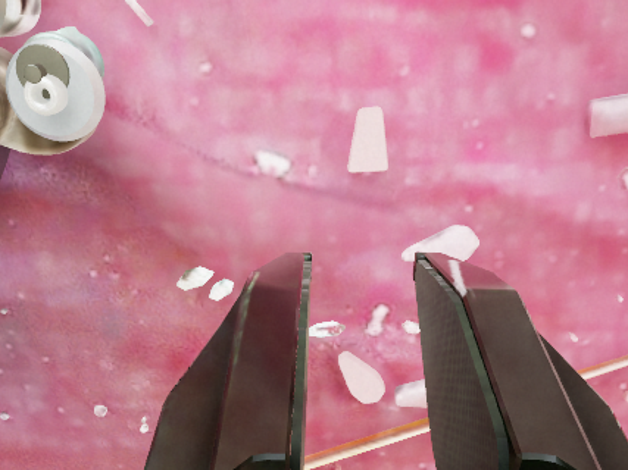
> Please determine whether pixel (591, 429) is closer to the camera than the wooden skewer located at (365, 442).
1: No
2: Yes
2
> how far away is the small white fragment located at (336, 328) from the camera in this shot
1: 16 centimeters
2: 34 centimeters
1
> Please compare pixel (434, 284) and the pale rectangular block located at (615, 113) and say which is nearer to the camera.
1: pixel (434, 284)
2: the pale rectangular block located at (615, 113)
1
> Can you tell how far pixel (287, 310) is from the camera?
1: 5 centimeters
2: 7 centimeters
2
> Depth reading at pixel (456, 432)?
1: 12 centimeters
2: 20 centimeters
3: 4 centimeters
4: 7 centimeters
4
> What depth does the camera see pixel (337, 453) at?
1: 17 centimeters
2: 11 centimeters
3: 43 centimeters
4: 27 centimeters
1
